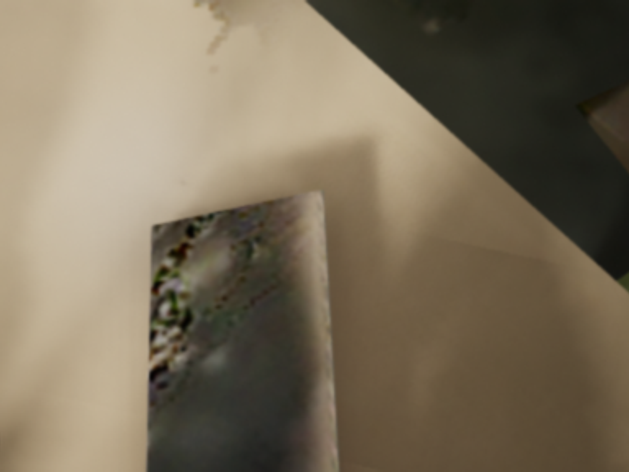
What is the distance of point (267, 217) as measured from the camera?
0.108 metres

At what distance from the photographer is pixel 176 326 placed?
4.01 inches

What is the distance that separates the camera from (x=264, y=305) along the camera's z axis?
0.104 meters

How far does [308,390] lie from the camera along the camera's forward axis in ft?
0.328

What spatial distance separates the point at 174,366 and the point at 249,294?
0.014 meters

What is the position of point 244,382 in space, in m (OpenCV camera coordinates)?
(-0.009, 0.019, 0.100)

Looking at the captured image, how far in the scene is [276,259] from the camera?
0.106m

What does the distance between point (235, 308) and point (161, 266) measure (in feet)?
0.038

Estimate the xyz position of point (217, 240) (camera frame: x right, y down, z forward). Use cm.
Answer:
(-1.3, 0.1, 10.6)

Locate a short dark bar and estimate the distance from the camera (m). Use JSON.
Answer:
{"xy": [248, 374], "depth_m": 0.100}

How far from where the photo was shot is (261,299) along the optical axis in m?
0.104

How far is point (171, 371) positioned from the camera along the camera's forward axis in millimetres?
100

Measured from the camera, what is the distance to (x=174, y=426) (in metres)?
0.097
